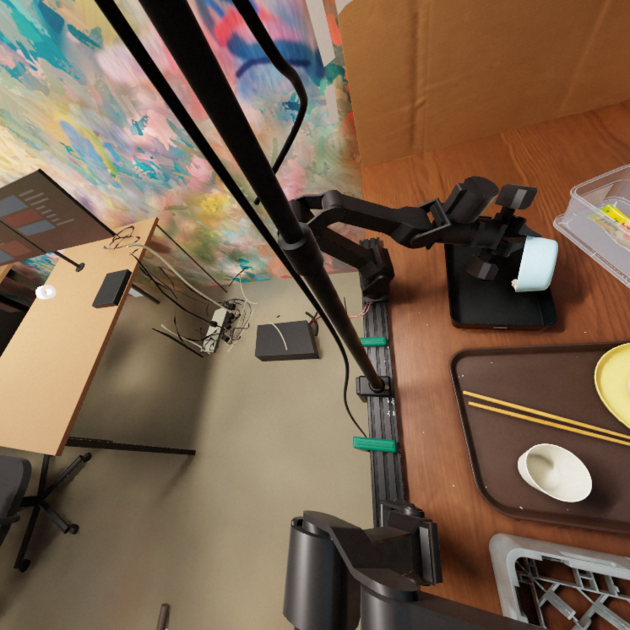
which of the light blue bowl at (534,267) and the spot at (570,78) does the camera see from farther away spot at (570,78)
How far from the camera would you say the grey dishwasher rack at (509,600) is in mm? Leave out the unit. 490
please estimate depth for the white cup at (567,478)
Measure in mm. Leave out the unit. 559
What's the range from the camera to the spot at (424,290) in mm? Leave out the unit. 797
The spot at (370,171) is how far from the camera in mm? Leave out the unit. 1053
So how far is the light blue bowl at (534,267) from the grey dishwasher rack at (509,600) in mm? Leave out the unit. 534
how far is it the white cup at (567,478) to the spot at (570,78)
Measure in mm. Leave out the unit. 992
